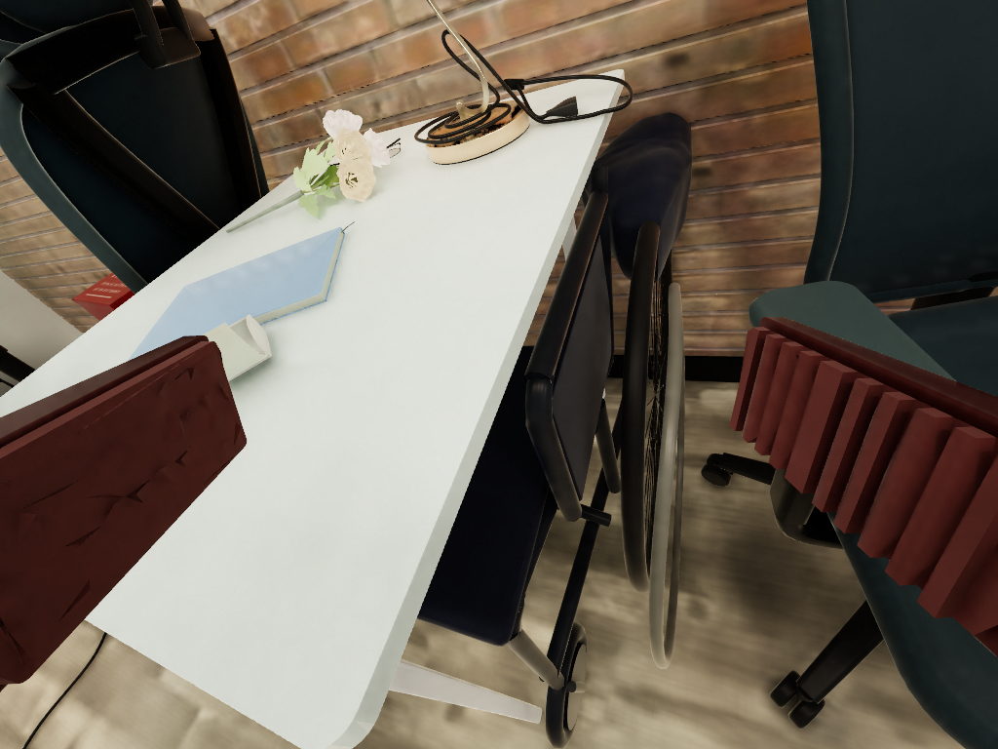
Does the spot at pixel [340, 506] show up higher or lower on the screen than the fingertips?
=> lower
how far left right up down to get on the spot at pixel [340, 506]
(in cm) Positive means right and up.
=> (-7.9, -12.1)
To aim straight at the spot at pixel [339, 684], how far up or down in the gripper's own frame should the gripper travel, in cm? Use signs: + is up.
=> -14.4
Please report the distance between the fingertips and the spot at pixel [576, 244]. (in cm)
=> 41.1
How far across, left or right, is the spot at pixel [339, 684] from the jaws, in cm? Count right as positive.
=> -6.0
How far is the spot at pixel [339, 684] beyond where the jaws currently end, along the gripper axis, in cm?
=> 3.3
